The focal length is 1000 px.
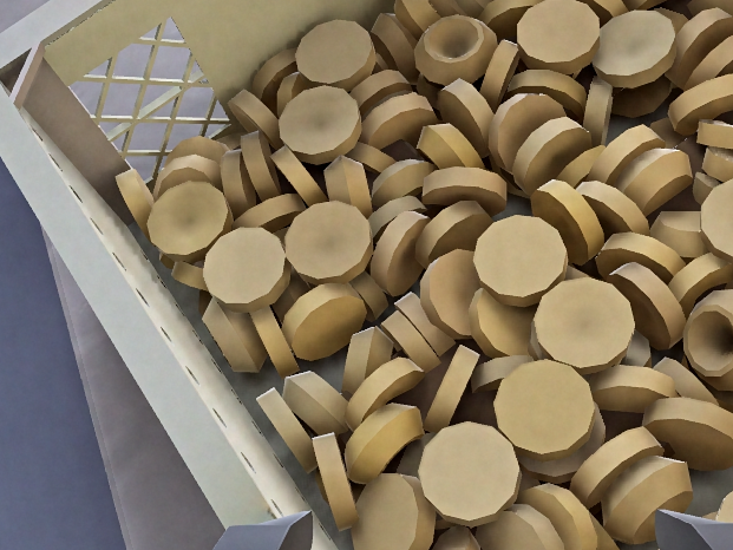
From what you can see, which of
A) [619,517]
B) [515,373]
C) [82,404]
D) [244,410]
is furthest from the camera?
[82,404]

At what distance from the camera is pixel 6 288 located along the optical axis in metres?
1.483

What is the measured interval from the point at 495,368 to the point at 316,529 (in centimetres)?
9.4

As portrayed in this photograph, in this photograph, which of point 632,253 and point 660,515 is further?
point 632,253

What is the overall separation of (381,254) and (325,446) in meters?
0.087

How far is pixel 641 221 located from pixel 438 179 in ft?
0.285

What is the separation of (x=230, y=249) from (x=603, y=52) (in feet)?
0.617

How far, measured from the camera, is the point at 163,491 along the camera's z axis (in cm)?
45.0

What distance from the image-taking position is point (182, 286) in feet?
1.613

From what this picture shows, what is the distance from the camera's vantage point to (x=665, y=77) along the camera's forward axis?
456 mm

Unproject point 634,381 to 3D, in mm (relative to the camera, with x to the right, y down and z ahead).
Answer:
(100, 40, 373)

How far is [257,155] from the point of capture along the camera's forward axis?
0.453m

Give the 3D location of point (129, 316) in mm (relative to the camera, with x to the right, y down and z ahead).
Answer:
(-80, 14, 337)

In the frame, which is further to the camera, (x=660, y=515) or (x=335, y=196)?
(x=335, y=196)

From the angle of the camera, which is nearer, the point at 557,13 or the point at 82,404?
the point at 557,13

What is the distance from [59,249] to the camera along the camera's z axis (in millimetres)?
355

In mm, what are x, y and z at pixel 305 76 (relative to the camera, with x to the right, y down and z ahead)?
(-29, -93, 469)

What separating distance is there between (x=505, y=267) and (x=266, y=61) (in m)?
0.168

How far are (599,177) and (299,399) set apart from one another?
156mm

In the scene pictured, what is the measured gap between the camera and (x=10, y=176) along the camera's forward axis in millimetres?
1581

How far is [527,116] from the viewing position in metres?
0.441

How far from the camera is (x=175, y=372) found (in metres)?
0.324

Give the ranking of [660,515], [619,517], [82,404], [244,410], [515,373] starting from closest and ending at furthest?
[660,515], [619,517], [515,373], [244,410], [82,404]
